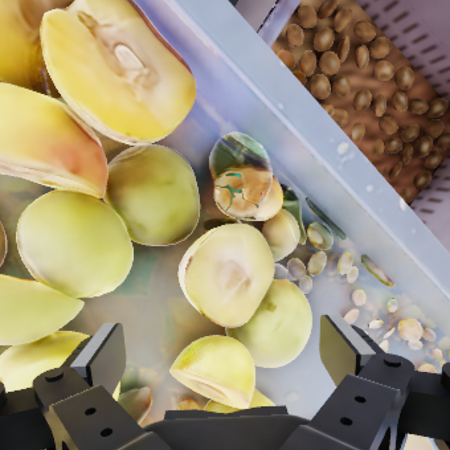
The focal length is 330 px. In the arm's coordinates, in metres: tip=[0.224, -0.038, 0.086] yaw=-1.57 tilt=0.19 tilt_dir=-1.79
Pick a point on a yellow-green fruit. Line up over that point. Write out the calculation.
Yellow-green fruit: at (54, 234)
Where the gripper would land: (211, 308)
Gap right in the picture ~ -0.072 m
Gap up in the picture ~ 0.045 m
Picture right, in the arm's axes = (cos(yaw), sin(yaw)) = (cos(-1.57), sin(-1.57)) = (0.001, -1.000)
Picture up, in the arm's axes = (-sin(yaw), cos(yaw)) = (1.000, 0.001)
Move = gap right * picture right + gap up * picture up = -0.072 * (0.001, -1.000) + 0.045 * (1.000, 0.001) = (0.045, 0.072) m
Target = tip + move = (0.224, -0.038) + (0.045, 0.072) = (0.269, 0.034) m
Distance to move = sqrt(0.045**2 + 0.072**2) = 0.085 m
Lined up to begin with (within 0.02 m)? 0.085 >= 0.02, so no
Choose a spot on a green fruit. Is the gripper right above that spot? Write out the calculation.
Green fruit: at (162, 212)
Where the gripper would land: (211, 308)
Gap right in the picture ~ -0.022 m
Gap up in the picture ~ 0.051 m
Picture right, in the arm's axes = (cos(yaw), sin(yaw)) = (cos(-1.57), sin(-1.57)) = (0.001, -1.000)
Picture up, in the arm's axes = (-sin(yaw), cos(yaw)) = (1.000, 0.001)
Move = gap right * picture right + gap up * picture up = -0.022 * (0.001, -1.000) + 0.051 * (1.000, 0.001) = (0.051, 0.022) m
Target = tip + move = (0.224, -0.038) + (0.051, 0.022) = (0.275, -0.016) m
Distance to move = sqrt(0.051**2 + 0.022**2) = 0.056 m
Lined up (within 0.02 m)? 0.056 >= 0.02, so no
